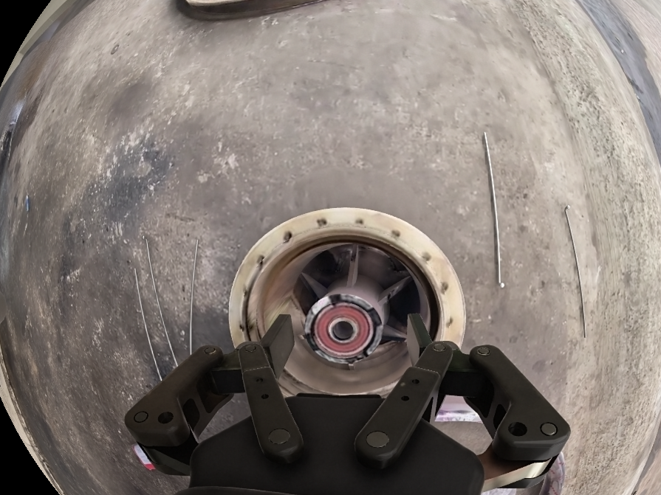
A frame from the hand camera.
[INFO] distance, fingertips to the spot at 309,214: 3 inches
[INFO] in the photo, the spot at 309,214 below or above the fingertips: above
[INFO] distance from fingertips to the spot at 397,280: 3 inches
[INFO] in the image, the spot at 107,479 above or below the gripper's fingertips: below
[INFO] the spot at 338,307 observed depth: 6 inches
